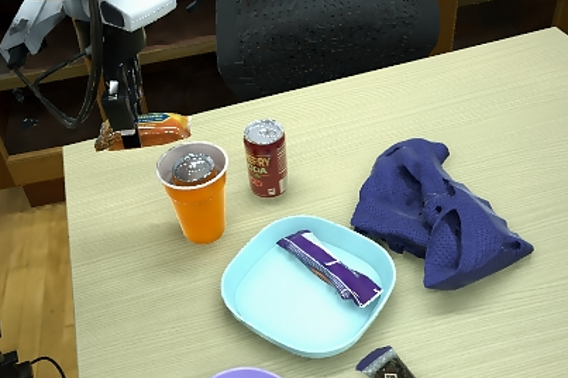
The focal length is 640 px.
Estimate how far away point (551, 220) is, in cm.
81.4
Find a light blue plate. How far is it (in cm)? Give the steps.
Location: (319, 319)
Edge pixels: (241, 251), (376, 318)
Span in pixels = sqrt((376 - 241)**2 + (318 - 251)**2) = 151 px
Physical span ~ 18.7 cm
Depth = focal length * physical span / span in pixels = 640 * 18.7 / 151 = 79.3 cm
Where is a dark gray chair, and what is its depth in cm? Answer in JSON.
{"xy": [241, 83], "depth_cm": 136.9}
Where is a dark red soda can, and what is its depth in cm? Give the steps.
Location: (275, 184)
Edge pixels: (262, 120), (268, 198)
Span in pixels = sqrt((268 - 262)**2 + (198 - 120)**2) = 78 px
Physical span ~ 11.0 cm
Depth = focal length * physical span / span in pixels = 640 * 11.0 / 78 = 90.3 cm
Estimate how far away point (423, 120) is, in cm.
100.2
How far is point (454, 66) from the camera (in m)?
1.105
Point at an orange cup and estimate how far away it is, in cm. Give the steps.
Location: (199, 210)
Edge pixels: (191, 141), (191, 242)
Span in pixels = 242 - 141 = 101 px
Physical span ~ 13.5 cm
Depth = focal length * physical span / span in pixels = 640 * 13.5 / 101 = 85.5 cm
